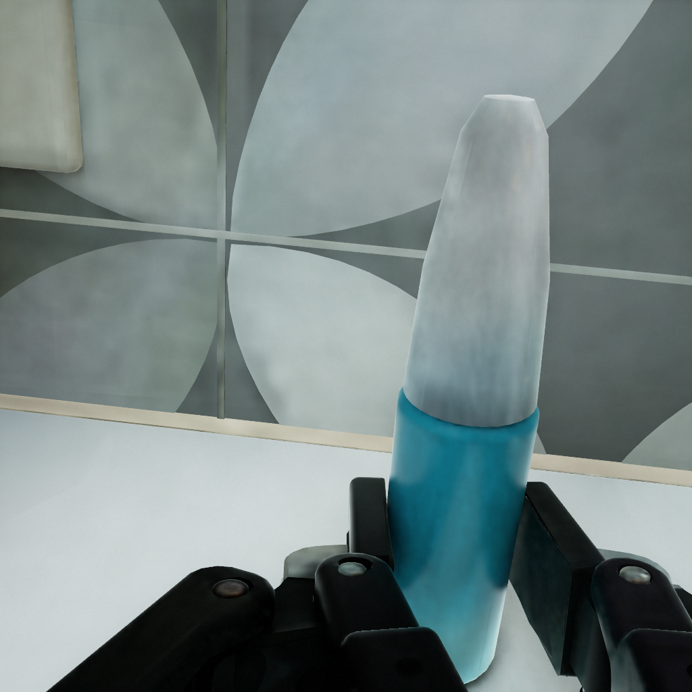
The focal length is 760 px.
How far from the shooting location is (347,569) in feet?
0.379

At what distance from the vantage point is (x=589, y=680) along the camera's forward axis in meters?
0.122

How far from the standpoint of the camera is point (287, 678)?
0.111m

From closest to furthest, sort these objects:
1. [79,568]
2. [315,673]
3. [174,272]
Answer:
[315,673], [79,568], [174,272]

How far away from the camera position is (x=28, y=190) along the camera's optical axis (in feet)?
0.721

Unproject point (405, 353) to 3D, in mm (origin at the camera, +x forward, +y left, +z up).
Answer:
(230, -18, -2)

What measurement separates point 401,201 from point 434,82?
32mm

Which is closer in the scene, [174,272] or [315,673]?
[315,673]

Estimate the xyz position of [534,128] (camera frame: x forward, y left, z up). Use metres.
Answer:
(0.118, -0.029, 0.034)

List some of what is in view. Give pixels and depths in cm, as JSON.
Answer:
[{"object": "teal tapered cylinder", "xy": [444, 409], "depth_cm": 13.3}]

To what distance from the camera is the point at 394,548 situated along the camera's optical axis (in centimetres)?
15.1

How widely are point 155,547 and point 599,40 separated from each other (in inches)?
6.63

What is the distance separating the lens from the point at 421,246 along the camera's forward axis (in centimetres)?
21.6

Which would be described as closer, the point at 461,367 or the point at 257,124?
the point at 461,367

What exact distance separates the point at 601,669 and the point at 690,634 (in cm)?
2.7

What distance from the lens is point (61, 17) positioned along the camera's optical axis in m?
0.194

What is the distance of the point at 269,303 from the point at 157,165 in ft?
0.165

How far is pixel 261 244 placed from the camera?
0.220 m
